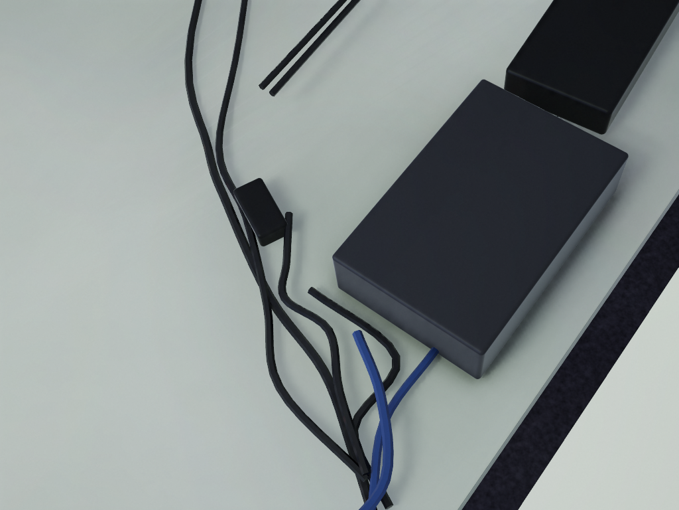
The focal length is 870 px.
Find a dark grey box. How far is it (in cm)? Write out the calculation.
Location: (514, 170)
Endpoints: (398, 327), (552, 114)
Span in pixels = sqrt((552 - 398)**2 + (327 - 114)**2) = 263 px
Actual span ~ 19.5 cm
Depth = focal length * actual span / span in pixels = 870 * 19.5 / 263 = 64.5 cm
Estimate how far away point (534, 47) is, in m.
0.694
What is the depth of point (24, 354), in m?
0.640
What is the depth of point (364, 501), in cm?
56.4
